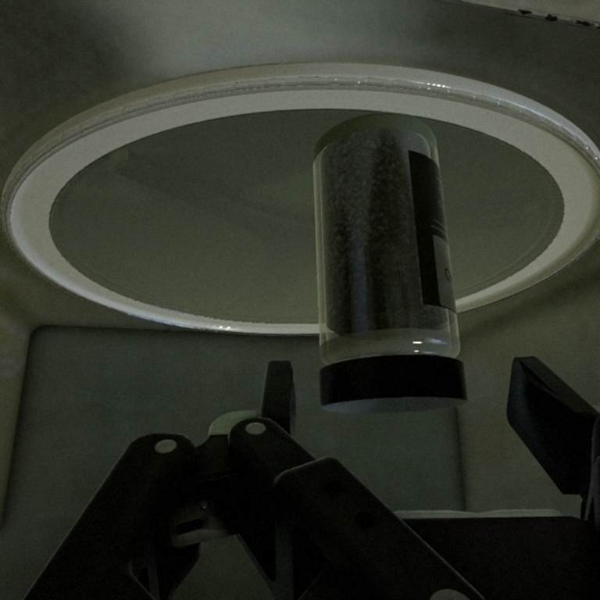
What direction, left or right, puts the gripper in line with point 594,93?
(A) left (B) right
B
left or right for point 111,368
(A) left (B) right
A
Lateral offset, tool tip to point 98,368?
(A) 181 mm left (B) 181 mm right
A
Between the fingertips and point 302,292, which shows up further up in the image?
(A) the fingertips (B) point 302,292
B
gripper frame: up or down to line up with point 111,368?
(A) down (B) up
A
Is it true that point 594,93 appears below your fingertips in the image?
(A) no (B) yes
A
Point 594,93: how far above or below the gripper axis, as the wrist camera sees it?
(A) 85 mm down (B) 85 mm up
B
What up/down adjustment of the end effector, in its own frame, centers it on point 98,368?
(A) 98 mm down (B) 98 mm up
A
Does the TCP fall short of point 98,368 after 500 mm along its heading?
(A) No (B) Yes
A
